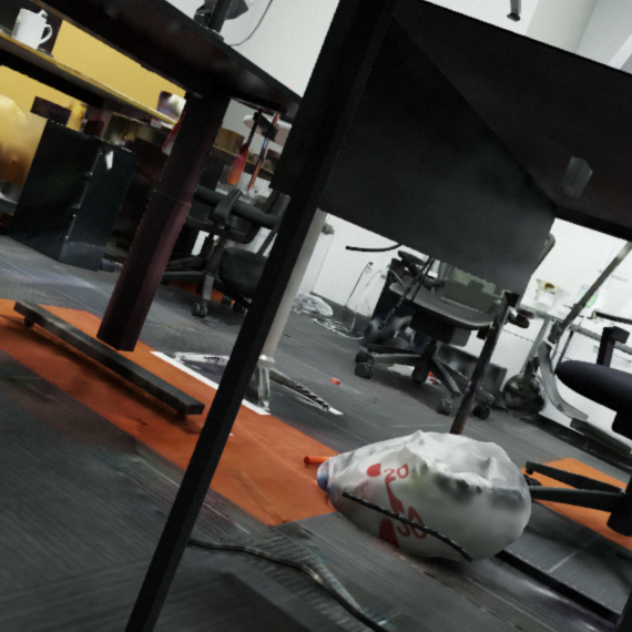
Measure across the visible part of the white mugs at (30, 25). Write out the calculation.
Actual span ≈ 13.2 cm
Opposite edges: (16, 18), (50, 35)
Span in the image = √((50 - 16)² + (35 - 18)²) = 38 px
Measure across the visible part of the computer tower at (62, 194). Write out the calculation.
Actual span ≈ 52.1 cm
Opposite edges: (41, 253), (84, 134)
Span in the image = √((84 - 41)² + (253 - 134)²) = 127 px
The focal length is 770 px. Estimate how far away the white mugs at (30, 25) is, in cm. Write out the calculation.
Depth = focal length · actual span / span in the image = 770 · 13.2 / 38 = 267.5 cm
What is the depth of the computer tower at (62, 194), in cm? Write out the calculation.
Depth = focal length · actual span / span in the image = 770 · 52.1 / 127 = 315.9 cm
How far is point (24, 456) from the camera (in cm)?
120.0
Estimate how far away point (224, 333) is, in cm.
303.6
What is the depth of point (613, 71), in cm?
73.0
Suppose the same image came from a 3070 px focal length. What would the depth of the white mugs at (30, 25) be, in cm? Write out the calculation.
Depth = focal length · actual span / span in the image = 3070 · 13.2 / 38 = 1066.4 cm
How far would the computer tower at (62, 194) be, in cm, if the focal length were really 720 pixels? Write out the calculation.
Depth = focal length · actual span / span in the image = 720 · 52.1 / 127 = 295.4 cm
